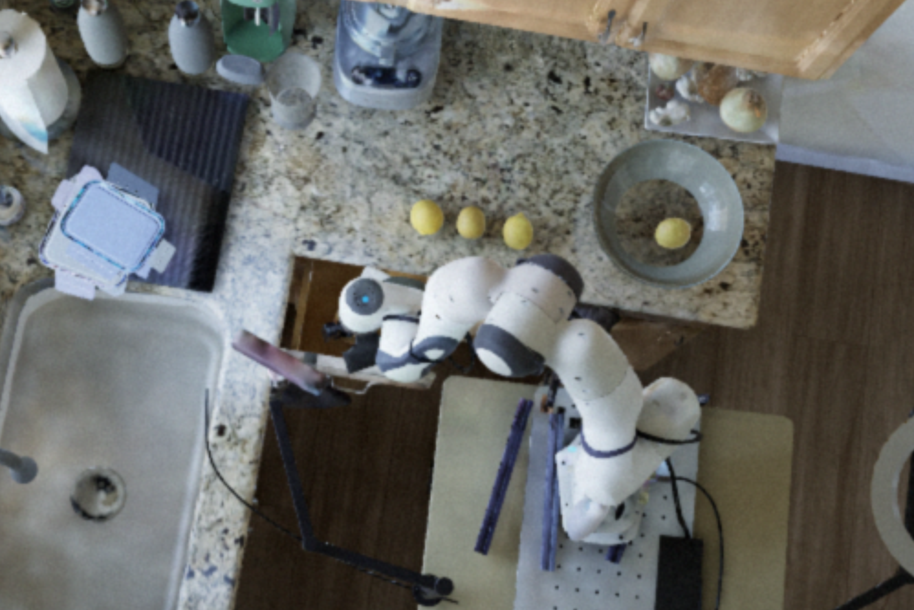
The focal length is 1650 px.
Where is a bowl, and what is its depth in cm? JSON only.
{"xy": [649, 169], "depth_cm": 322.2}
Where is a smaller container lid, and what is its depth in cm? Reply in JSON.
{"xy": [112, 217], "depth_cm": 313.3}
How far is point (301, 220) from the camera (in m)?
3.187
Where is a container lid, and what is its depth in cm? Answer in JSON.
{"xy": [66, 283], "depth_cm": 310.4}
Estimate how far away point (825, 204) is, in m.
4.234
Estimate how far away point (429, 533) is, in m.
3.123
